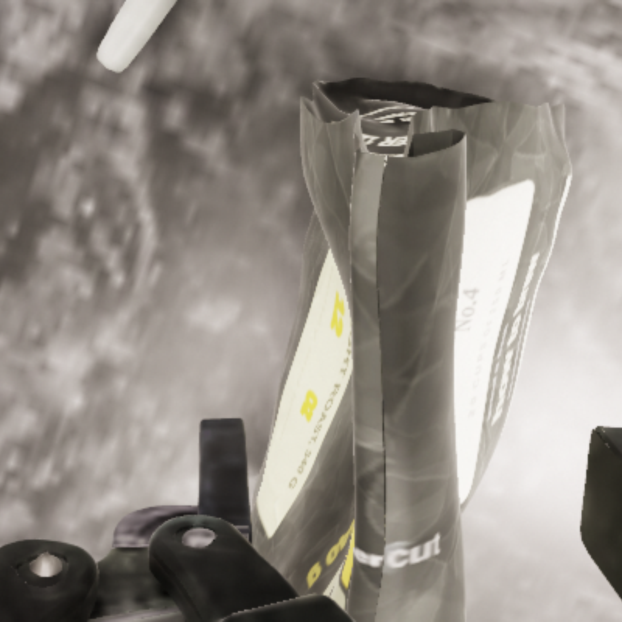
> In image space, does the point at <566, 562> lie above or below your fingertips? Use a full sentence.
The point at <566, 562> appears below the fingertips in the image.
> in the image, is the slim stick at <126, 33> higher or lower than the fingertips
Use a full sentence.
The slim stick at <126, 33> is higher in the image.
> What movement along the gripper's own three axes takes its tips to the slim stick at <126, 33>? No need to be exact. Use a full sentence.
The three-part move needed to put the fingertips on the slim stick at <126, 33> is 6 centimeters left, 7 centimeters up and 11 centimeters forward.
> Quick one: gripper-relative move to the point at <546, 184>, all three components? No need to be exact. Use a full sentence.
To touch the point at <546, 184>, the robot must shift its gripper 4 centimeters right, 4 centimeters up and 7 centimeters forward.
